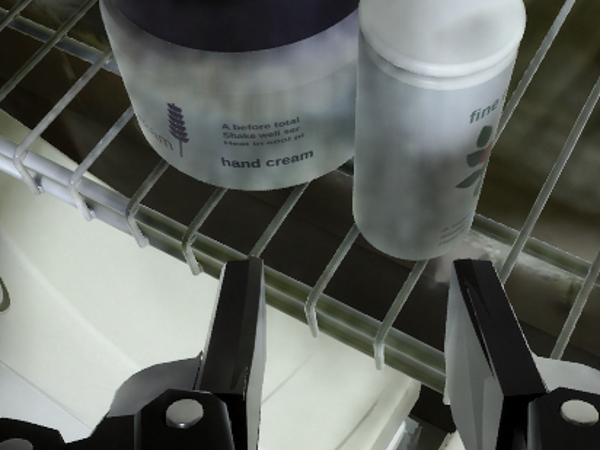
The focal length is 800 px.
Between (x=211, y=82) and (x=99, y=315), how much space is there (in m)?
0.311

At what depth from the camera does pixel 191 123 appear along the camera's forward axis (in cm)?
25.1

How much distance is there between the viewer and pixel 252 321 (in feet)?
0.383

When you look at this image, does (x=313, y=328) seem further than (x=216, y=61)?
Yes

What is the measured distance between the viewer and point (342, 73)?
0.787 feet

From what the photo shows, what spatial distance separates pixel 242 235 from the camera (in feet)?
3.681

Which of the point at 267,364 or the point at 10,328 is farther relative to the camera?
the point at 10,328

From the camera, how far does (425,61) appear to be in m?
0.186

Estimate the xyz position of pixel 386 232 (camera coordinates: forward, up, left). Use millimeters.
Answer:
(251, -2, -27)

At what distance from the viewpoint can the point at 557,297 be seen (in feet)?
2.650

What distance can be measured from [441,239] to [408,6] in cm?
8.2

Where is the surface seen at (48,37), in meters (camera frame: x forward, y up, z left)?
(0.330, 0.077, 0.103)

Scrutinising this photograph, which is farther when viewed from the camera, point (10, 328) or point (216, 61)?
point (10, 328)

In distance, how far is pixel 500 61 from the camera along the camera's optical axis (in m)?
0.189

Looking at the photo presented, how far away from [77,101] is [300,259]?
359 mm

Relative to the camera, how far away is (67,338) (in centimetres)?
51.9

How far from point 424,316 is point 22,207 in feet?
2.043

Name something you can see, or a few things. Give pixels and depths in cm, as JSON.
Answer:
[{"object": "white cylindrical container", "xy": [462, 75], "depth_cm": 18.7}, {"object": "white jar", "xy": [274, 144], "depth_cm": 25.5}]
